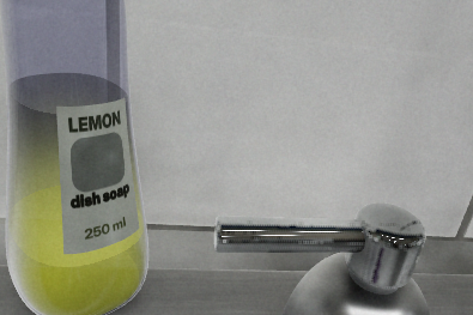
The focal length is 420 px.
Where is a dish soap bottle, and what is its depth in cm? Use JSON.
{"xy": [60, 94], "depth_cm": 12.6}
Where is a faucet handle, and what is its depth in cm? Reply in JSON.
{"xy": [383, 240], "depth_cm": 13.1}
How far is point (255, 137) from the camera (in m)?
0.209
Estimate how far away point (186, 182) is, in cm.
21.6
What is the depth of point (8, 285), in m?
0.174
